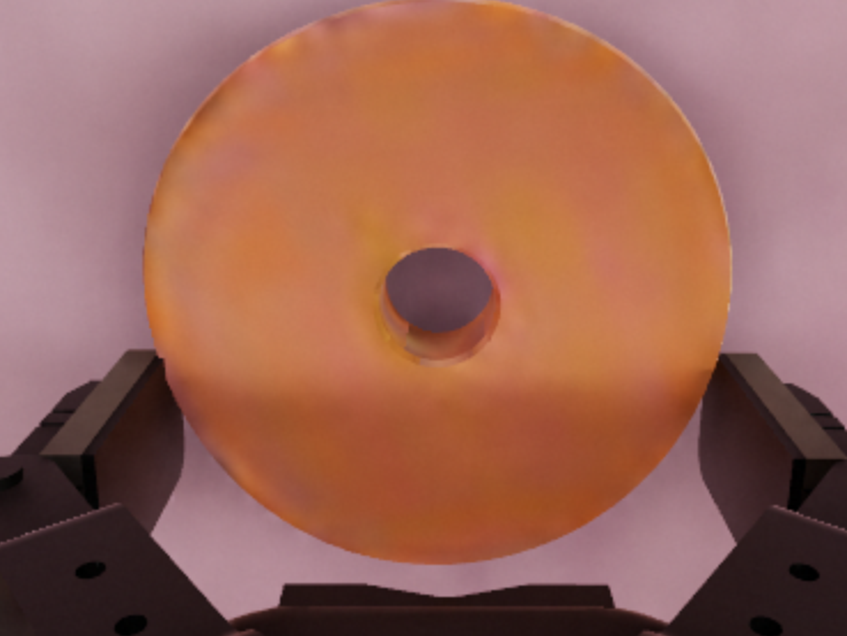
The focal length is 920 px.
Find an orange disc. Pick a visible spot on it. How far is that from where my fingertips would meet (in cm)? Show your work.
Where the fingertips would meet: pixel (442, 393), depth: about 15.3 cm
Orange disc: pixel (379, 402), depth: about 13.9 cm
Ahead = object depth - fingertip depth = 13.9 - 15.3 = -1.4 cm
Right of the fingertips: about -0.9 cm
Down from the fingertips: about -0.1 cm
Straight-line distance = sqrt(ahead^2 + right^2 + down^2) = sqrt((-1.4)^2 + (-0.9)^2 + (-0.1)^2) = 1.7 cm
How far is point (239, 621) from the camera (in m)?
0.08
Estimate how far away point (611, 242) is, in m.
0.13
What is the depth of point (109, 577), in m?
0.08
